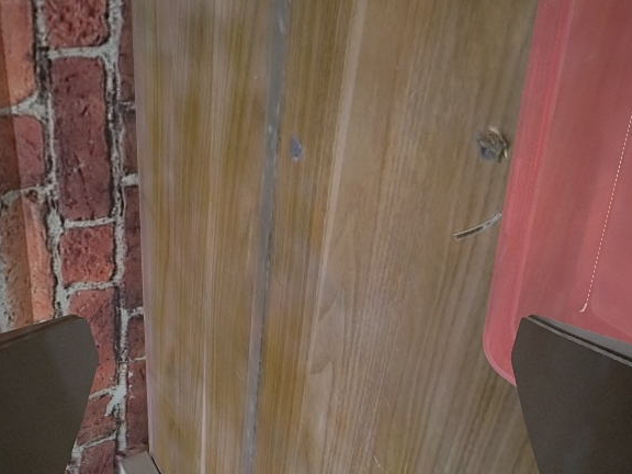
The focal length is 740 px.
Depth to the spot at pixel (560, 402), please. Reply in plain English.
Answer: Measured from the camera, the spot at pixel (560, 402) is 10 centimeters away.
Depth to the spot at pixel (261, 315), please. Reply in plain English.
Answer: Measured from the camera, the spot at pixel (261, 315) is 62 centimeters away.
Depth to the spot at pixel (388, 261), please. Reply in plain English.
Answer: Measured from the camera, the spot at pixel (388, 261) is 44 centimeters away.
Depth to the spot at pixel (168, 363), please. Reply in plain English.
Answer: Measured from the camera, the spot at pixel (168, 363) is 89 centimeters away.
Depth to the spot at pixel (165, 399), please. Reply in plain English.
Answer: Measured from the camera, the spot at pixel (165, 399) is 95 centimeters away.
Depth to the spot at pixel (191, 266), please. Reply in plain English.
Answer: Measured from the camera, the spot at pixel (191, 266) is 74 centimeters away.
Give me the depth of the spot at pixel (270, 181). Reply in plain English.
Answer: The range from the camera to the spot at pixel (270, 181) is 55 centimeters.
